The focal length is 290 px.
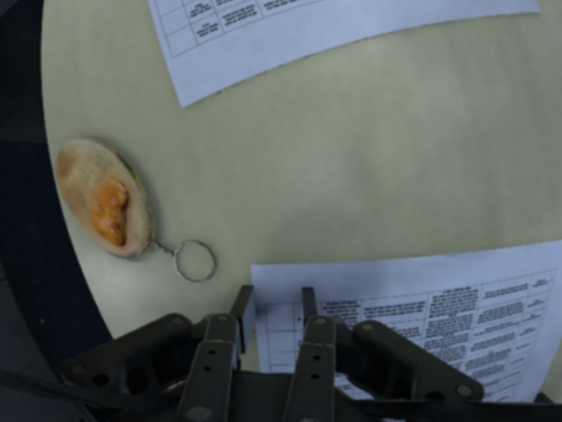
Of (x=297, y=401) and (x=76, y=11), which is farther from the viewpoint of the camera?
(x=76, y=11)

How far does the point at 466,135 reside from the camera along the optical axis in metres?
0.141

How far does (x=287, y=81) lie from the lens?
0.462 feet

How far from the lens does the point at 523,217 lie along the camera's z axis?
147 mm

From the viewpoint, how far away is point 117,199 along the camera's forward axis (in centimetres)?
14.3

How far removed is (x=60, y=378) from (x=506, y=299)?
1889 mm

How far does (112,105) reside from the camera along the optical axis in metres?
0.145

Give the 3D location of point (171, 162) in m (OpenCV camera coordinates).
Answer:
(-0.060, -0.026, 0.149)

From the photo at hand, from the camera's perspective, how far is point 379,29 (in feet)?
0.434

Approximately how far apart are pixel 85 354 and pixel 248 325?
0.263ft

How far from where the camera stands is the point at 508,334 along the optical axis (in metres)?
0.159

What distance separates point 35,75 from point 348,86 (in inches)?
18.14

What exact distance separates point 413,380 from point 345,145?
0.114 metres

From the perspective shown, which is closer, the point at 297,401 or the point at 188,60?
the point at 297,401

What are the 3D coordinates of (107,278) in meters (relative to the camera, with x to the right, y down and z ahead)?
(-0.114, 0.044, 0.161)

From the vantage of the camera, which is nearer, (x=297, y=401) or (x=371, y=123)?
(x=297, y=401)

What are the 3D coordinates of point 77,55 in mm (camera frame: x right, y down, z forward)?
(-138, -102, 140)

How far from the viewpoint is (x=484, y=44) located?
0.131 metres

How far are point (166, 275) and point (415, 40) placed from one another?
0.663 ft

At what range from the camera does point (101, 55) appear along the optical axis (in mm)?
140

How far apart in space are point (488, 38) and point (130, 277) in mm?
279
